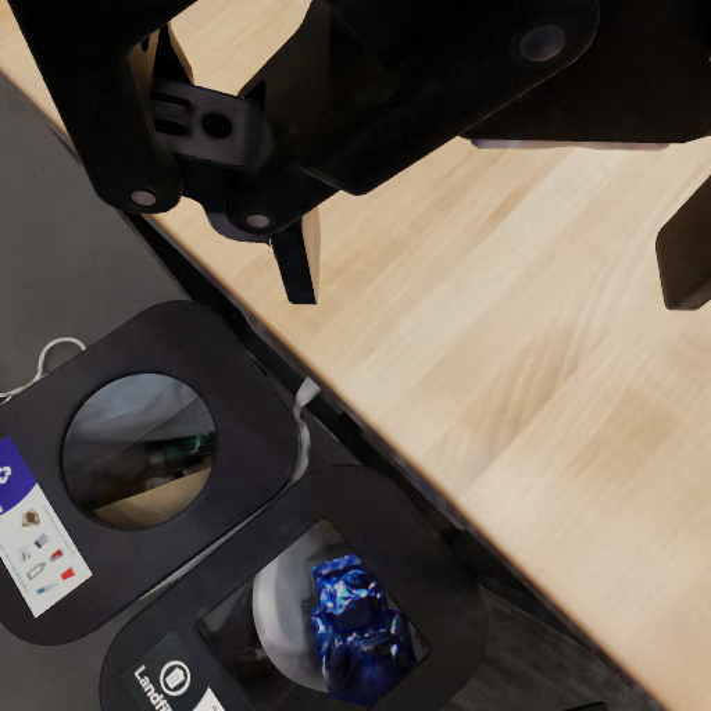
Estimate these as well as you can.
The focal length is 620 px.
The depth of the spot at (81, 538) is 28 inches.
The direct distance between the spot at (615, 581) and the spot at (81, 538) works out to 25 inches.
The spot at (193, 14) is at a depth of 14 inches.
